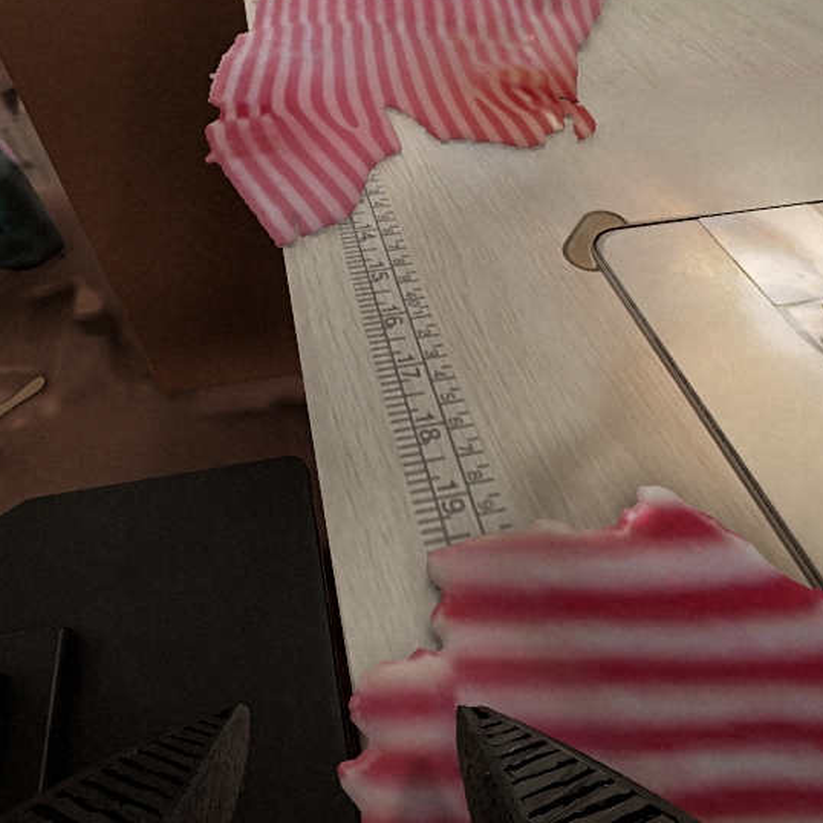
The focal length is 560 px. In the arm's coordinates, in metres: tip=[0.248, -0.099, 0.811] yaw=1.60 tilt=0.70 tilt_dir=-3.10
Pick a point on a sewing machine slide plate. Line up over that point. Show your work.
Sewing machine slide plate: pixel (791, 269)
Going straight down, the gripper lands at: (367, 790)
Error right in the image ≈ 0.174 m
Error up in the image ≈ 0.160 m
Image right, in the arm's axes = (cos(yaw), sin(yaw)) = (cos(1.60), sin(1.60)) = (-0.029, 1.000)
Image up, in the arm's axes = (-sin(yaw), cos(yaw)) = (-1.000, -0.029)
Move = error right * image right + error up * image up = 0.174 * (-0.029, 1.000) + 0.160 * (-1.000, -0.029) = (-0.165, 0.169) m
Target = tip + move = (0.248, -0.099) + (-0.165, 0.169) = (0.083, 0.070) m
Length of the move = sqrt((-0.165)^2 + 0.169^2) = 0.236 m
Already lined up (within 0.02 m)? 0.236 >= 0.02, so no
